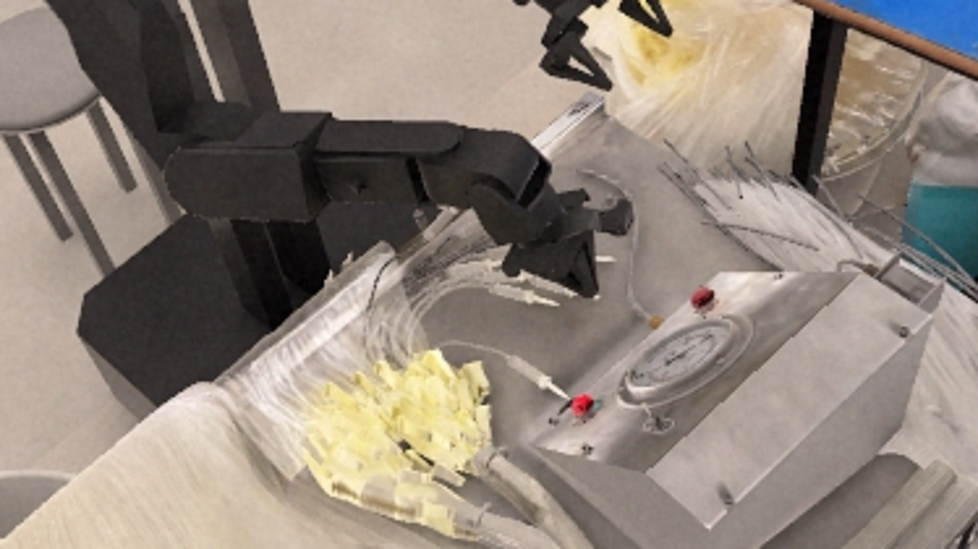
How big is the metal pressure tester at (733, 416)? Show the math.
Physical size ≈ 32.9 cm
Opposite edges: (617, 527), (899, 259)
Size in the image = √((899 − 617)² + (527 − 259)²) = 389 px
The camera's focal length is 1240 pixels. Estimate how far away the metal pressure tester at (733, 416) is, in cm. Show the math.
Distance = focal length × physical size ÷ size in the image = 1240 × 32.9 ÷ 389 = 104.9 cm
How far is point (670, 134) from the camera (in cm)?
202.4
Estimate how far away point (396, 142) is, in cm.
122.4
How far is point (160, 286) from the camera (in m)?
2.22
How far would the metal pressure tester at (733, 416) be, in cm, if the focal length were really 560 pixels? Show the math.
Distance = focal length × physical size ÷ size in the image = 560 × 32.9 ÷ 389 = 47.4 cm
